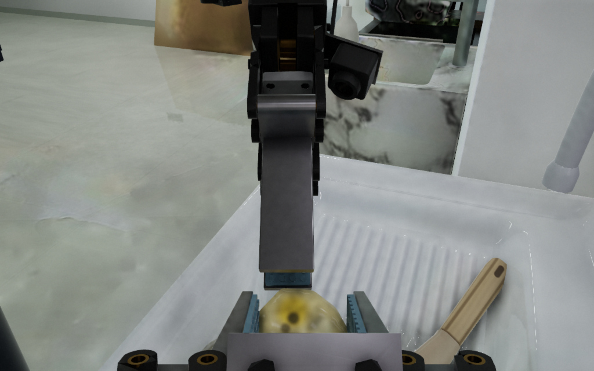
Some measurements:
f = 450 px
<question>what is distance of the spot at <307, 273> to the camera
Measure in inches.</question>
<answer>8.8 inches</answer>
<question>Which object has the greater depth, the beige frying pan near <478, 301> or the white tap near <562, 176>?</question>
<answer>the beige frying pan</answer>
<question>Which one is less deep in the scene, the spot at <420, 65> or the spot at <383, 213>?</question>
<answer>the spot at <383, 213></answer>
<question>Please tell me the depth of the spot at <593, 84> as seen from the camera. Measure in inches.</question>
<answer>12.3 inches</answer>
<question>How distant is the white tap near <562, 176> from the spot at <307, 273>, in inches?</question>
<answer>9.6 inches</answer>
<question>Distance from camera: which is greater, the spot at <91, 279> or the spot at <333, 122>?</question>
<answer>the spot at <91, 279></answer>
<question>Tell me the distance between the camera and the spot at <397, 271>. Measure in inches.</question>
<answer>23.9 inches</answer>
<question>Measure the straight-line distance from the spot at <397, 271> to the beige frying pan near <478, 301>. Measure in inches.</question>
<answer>4.2 inches</answer>
